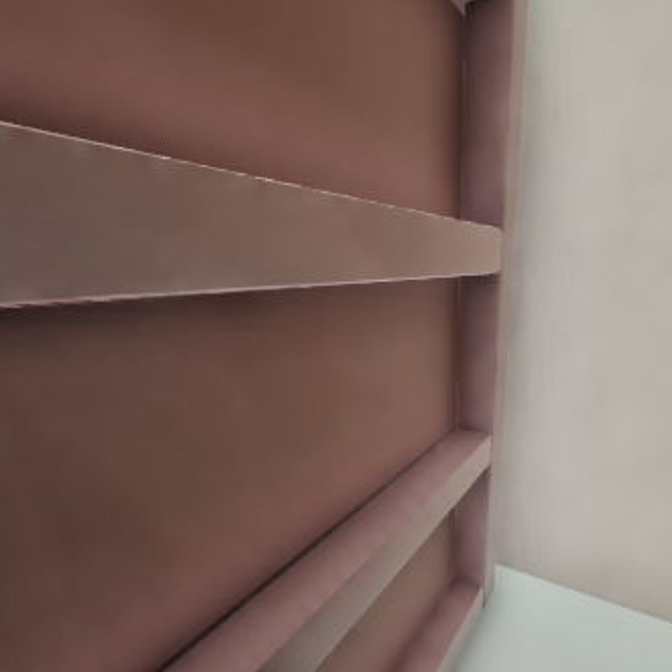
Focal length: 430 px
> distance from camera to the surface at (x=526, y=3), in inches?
Around 5.9 in
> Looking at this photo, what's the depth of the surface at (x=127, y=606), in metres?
Around 0.069 m
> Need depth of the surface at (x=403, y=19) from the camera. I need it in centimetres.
Around 12.4 cm
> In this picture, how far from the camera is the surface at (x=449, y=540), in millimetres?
Around 171 mm
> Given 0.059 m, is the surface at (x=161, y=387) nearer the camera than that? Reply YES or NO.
NO
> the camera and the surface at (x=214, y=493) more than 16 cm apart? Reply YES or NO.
NO
